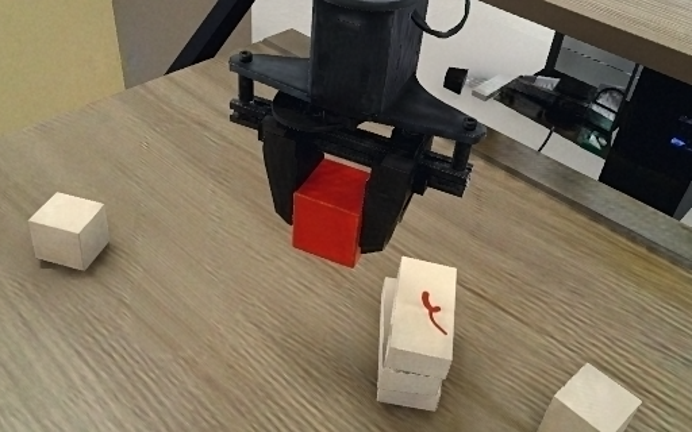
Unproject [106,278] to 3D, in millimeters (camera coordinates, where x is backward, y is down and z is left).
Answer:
(-379, 36, 136)

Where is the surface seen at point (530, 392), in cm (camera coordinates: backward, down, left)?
(-34.3, 9.0, -9.4)

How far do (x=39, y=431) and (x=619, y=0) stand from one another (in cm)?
39.4

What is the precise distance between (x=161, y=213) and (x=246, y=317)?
10.4 cm

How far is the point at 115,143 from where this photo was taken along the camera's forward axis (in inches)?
18.86

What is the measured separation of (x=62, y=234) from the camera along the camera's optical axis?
1.198 feet

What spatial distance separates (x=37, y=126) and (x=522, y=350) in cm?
37.1

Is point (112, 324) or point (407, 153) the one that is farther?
point (112, 324)

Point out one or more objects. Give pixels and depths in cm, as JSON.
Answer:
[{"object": "red cube", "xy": [318, 222], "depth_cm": 27.6}, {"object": "off-white block", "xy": [62, 223], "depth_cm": 36.7}]

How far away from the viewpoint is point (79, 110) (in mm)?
508

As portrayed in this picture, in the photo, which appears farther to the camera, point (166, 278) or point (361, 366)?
point (166, 278)

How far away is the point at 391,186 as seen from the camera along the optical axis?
249 mm

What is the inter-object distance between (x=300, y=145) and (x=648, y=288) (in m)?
0.258

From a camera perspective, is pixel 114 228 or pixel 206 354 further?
pixel 114 228

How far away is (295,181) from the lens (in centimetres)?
27.0

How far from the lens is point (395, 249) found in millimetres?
417

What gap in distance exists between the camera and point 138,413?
1.036ft

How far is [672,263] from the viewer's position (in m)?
0.427
